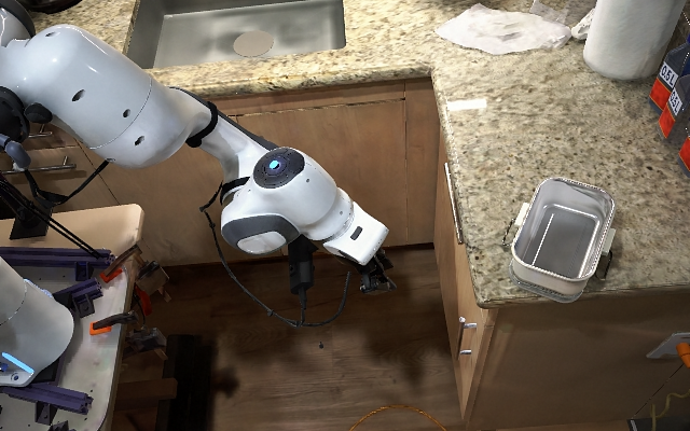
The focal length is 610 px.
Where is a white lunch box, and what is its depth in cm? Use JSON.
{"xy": [569, 241], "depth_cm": 100.2}
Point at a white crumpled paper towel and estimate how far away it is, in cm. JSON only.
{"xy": [529, 29], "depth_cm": 134.8}
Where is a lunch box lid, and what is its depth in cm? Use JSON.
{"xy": [525, 286], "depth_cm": 96.6}
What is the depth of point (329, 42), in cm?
161.8
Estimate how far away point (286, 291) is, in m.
1.997
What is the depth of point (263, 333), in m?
1.915
